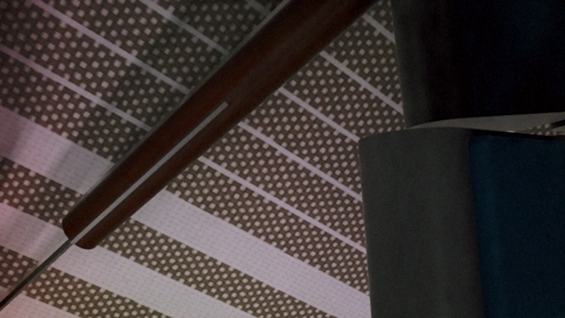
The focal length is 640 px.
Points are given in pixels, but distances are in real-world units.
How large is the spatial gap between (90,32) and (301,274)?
0.289 ft

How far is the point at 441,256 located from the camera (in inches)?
2.73

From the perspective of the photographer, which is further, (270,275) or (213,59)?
(270,275)

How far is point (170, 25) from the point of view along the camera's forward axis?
141 millimetres

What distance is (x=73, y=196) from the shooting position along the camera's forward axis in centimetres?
15.6

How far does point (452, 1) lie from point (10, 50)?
3.62 inches

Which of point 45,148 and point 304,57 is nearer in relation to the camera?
point 304,57

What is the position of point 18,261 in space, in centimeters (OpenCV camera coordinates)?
(-6.7, 2.6, 16.1)

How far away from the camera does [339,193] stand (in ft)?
0.561

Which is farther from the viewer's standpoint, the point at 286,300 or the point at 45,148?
the point at 286,300

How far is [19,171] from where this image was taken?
0.150 meters

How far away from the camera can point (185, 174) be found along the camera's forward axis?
0.522 ft

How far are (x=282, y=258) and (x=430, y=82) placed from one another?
0.089 meters

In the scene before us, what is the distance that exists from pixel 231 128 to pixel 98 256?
6.6 centimetres

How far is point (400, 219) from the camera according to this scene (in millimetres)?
71

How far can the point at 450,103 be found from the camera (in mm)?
101

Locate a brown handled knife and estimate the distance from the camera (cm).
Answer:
[281, 49], 11.1 cm

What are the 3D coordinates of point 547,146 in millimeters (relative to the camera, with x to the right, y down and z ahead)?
(33, -2, 79)
